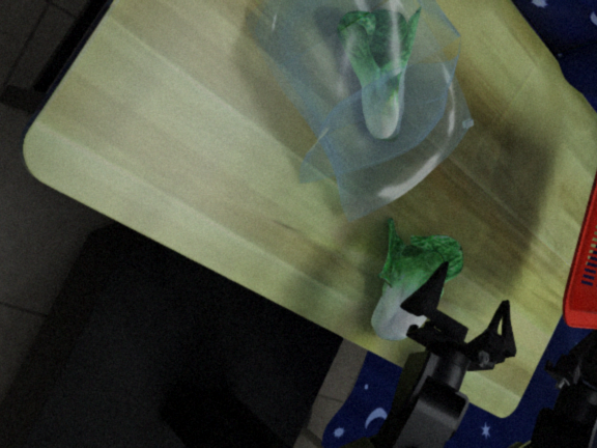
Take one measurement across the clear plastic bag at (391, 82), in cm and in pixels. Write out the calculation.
True size ≈ 21.6 cm
Edges: (300, 113), (456, 61)
Size in pixels = √((456 - 300)² + (113 - 61)²) = 164 px
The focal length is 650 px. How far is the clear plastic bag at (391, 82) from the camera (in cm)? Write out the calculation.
Distance = focal length × true size / size in pixels = 650 × 21.6 / 164 = 85.6 cm
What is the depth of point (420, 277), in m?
0.94
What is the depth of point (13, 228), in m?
1.34
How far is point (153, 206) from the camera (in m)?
0.76
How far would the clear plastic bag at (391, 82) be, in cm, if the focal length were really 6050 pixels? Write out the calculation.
Distance = focal length × true size / size in pixels = 6050 × 21.6 / 164 = 796.8 cm
